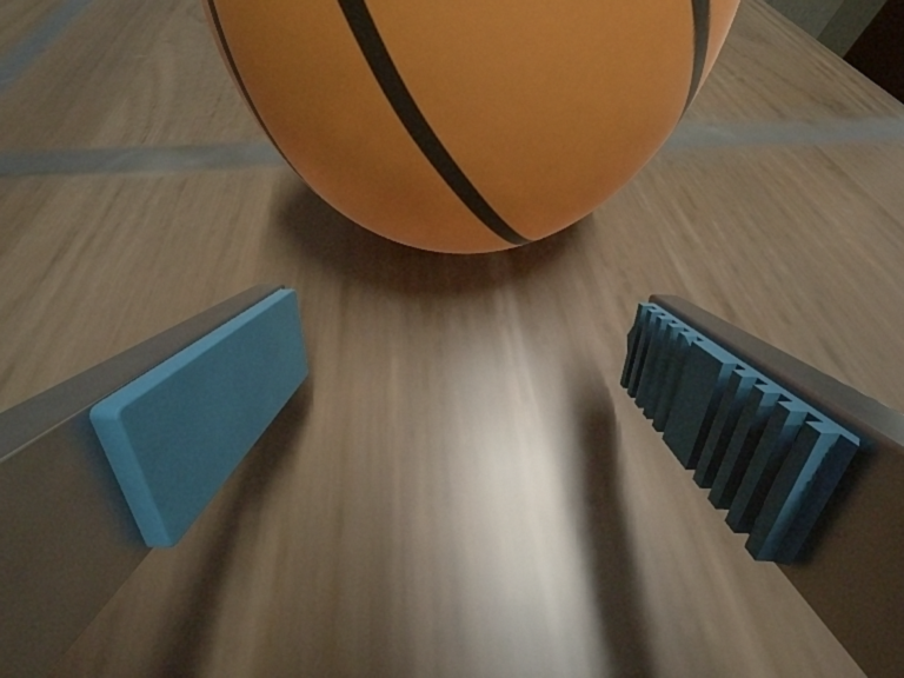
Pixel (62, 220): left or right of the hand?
left
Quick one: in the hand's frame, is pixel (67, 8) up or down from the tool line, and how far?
up by 13.6 cm
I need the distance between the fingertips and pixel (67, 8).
about 37.7 cm
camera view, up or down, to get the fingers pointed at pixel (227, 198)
up
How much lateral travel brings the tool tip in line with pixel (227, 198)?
left by 9.5 cm
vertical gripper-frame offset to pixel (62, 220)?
up by 1.8 cm
